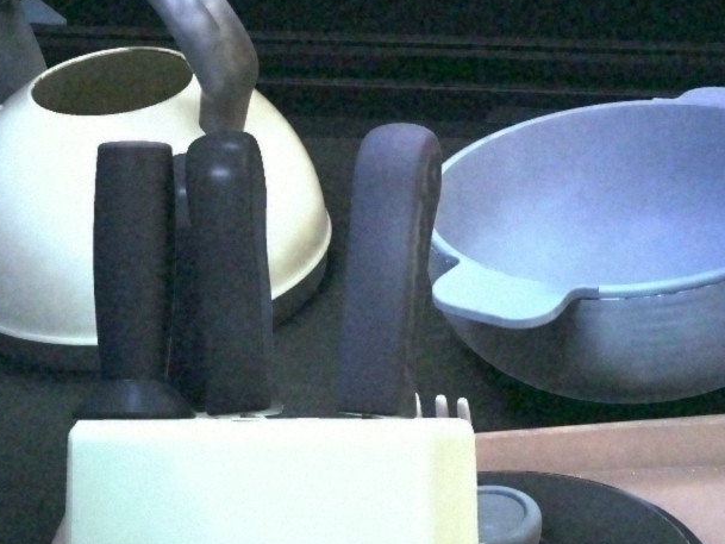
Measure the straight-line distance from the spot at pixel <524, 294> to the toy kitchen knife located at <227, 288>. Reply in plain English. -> roughly 203 mm
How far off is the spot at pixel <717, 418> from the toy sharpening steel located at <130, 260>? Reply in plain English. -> They're about 248 mm apart.
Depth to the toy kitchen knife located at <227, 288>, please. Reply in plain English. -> It's about 463 mm away.
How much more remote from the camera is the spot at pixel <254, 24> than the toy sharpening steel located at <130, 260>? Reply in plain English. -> About 529 mm.
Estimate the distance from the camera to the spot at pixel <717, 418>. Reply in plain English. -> 666 mm from the camera.
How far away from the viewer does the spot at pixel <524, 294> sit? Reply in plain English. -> Close to 654 mm.
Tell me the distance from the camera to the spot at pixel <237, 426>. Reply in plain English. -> Approximately 455 mm.
